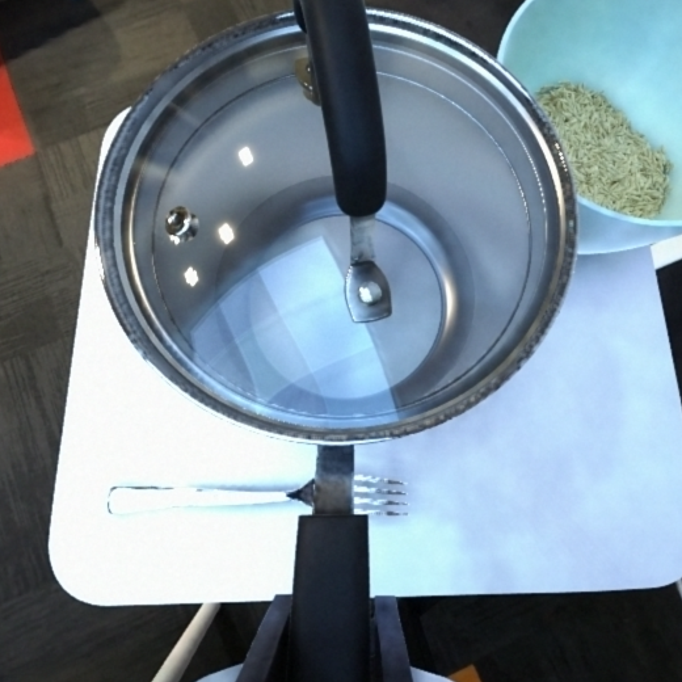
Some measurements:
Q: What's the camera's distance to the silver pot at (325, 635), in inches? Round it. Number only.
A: 3
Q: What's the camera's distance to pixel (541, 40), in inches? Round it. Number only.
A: 8
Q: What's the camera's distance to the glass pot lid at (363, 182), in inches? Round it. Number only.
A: 3
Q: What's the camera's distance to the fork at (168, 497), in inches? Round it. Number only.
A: 7
